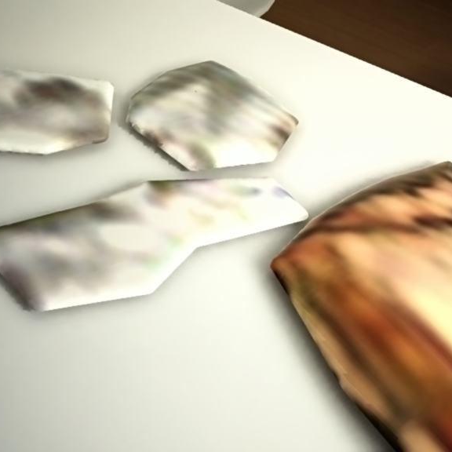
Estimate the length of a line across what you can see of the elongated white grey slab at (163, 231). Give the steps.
Real size ~ 13.0 cm
Endpoints: (7, 280), (288, 193)
Size in pixels = sqrt((288 - 7)**2 + (280 - 193)**2) = 294 px
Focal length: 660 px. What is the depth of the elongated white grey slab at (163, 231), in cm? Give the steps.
Depth = focal length * real size / size in pixels = 660 * 13.0 / 294 = 29.2 cm
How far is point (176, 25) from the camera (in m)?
0.437
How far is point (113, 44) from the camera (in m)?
0.410
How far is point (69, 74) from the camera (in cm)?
38.0
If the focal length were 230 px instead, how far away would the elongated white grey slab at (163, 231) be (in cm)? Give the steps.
Depth = focal length * real size / size in pixels = 230 * 13.0 / 294 = 10.2 cm
